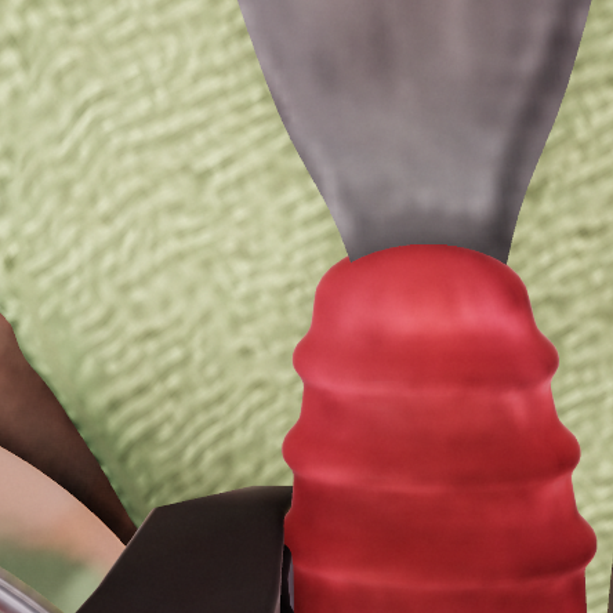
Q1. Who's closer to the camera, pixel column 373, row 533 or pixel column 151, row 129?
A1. Pixel column 373, row 533

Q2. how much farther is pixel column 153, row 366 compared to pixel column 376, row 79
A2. 42 mm

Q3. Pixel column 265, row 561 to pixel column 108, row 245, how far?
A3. 46 mm

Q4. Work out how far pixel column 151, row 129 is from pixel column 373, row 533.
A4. 48 mm

